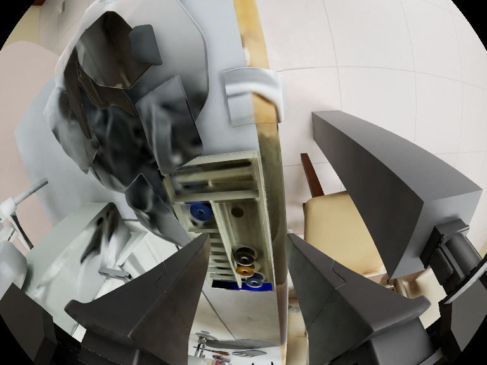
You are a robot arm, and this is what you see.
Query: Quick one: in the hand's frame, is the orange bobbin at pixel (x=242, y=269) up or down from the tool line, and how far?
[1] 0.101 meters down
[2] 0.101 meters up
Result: [1]
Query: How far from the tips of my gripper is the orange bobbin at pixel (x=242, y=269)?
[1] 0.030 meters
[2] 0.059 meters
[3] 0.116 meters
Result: [3]
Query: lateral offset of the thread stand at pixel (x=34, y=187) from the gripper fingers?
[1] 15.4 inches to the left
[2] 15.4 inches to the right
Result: [1]
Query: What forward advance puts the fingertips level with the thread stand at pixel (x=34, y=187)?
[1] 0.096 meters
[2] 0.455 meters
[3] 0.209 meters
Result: [1]
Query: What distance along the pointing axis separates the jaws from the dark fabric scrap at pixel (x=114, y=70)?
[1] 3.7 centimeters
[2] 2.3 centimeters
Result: [1]
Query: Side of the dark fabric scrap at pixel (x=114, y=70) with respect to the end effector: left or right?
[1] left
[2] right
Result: [1]
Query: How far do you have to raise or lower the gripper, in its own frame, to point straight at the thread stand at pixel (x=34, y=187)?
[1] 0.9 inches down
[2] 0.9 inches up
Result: [1]
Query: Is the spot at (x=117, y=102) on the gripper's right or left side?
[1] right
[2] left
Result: [2]
